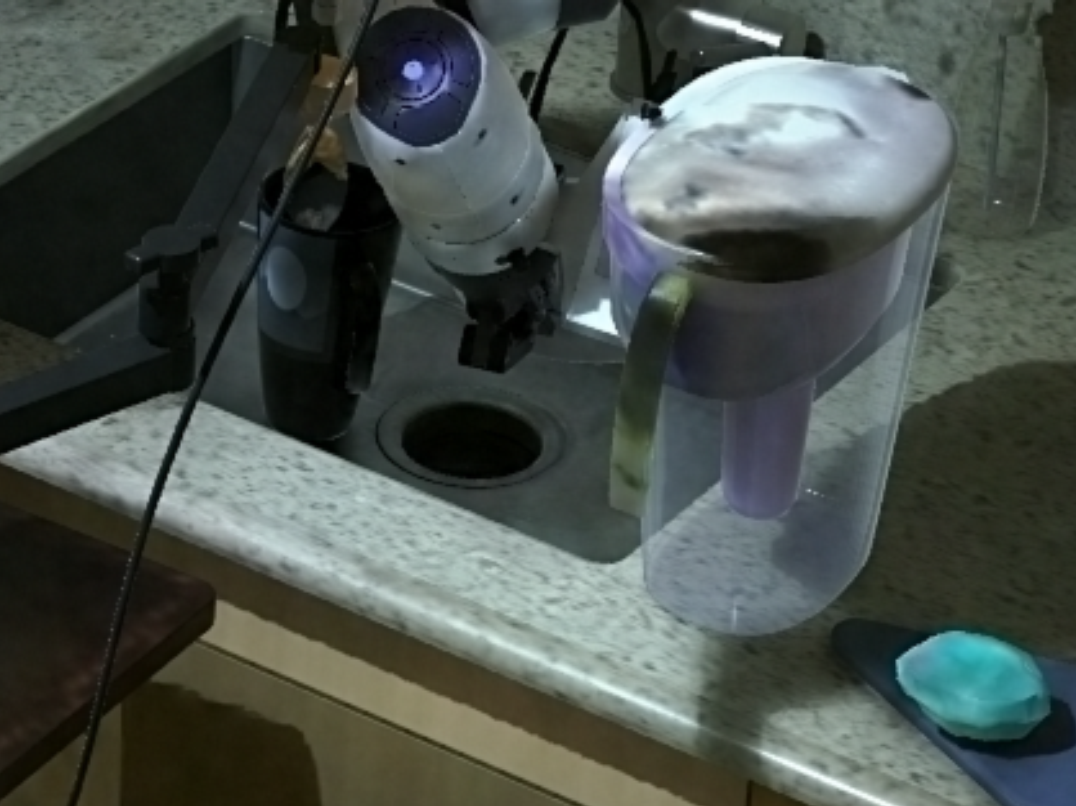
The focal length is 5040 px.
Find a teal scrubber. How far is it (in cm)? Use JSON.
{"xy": [987, 675], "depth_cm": 253.0}
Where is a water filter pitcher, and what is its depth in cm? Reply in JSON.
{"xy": [765, 524], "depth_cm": 258.5}
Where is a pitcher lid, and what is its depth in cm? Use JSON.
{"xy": [768, 168], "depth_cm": 251.7}
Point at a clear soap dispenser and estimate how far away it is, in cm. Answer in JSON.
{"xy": [992, 114], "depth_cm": 296.1}
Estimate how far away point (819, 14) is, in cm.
309.4
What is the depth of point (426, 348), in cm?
315.8
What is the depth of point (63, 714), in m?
2.556
